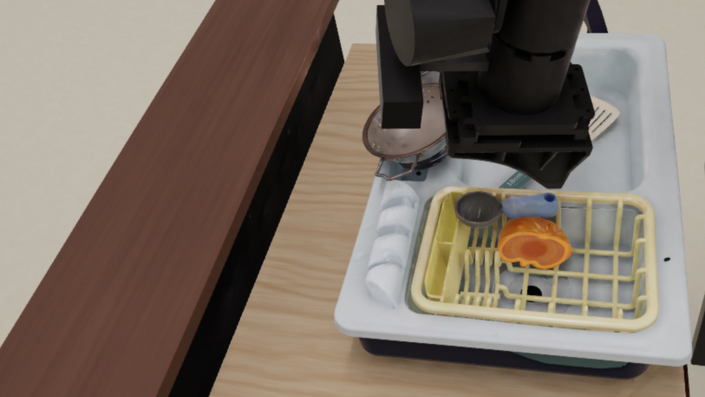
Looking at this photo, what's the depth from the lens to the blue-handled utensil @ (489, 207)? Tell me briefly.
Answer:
0.658 m, roughly.
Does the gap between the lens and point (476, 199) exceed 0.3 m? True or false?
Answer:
True.
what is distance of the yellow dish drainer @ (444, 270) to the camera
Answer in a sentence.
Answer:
The yellow dish drainer @ (444, 270) sits about 0.658 m away.
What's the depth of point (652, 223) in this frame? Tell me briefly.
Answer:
0.613 m from the camera.
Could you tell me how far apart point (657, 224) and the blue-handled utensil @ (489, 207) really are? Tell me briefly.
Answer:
Straight line: 0.138 m.
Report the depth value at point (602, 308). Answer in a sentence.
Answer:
It's roughly 0.638 m from the lens.
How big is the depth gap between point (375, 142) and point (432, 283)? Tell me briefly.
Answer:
Estimated 0.102 m.
